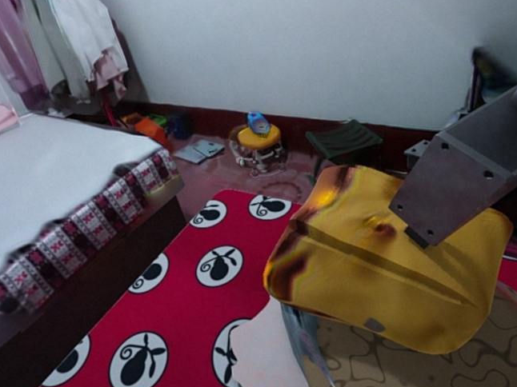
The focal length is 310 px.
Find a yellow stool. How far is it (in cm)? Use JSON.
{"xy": [250, 139], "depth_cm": 180.1}
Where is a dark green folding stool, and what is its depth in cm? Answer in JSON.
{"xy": [342, 132], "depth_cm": 149.9}
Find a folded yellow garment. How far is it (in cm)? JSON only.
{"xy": [347, 225], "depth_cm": 37.5}
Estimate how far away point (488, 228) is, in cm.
33.2
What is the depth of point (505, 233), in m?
0.331
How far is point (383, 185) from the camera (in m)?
0.390
